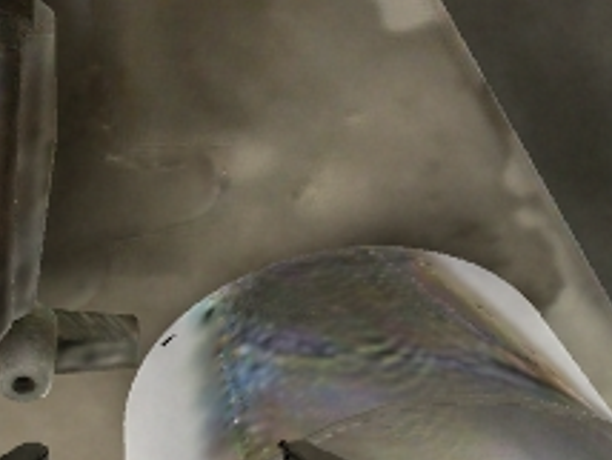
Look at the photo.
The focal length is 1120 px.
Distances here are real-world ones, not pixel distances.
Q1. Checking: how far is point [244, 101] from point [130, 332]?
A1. My estimate is 7.7 cm.

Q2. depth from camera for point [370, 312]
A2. Its depth is about 34.1 cm.

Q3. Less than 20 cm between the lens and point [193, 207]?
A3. No.

